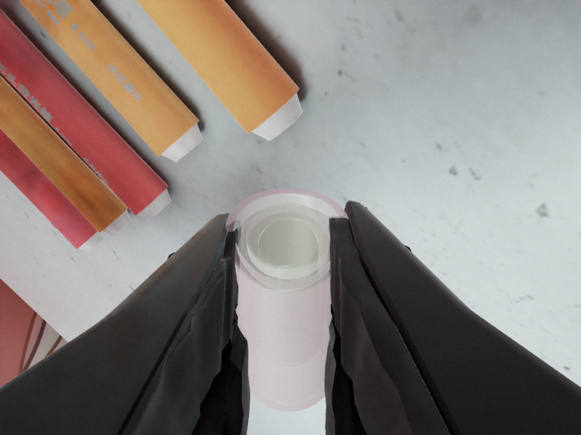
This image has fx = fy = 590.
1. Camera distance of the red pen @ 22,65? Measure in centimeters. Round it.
20 centimeters
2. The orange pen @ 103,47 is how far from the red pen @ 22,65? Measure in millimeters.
53 millimeters
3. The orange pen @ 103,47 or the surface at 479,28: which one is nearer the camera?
the surface at 479,28
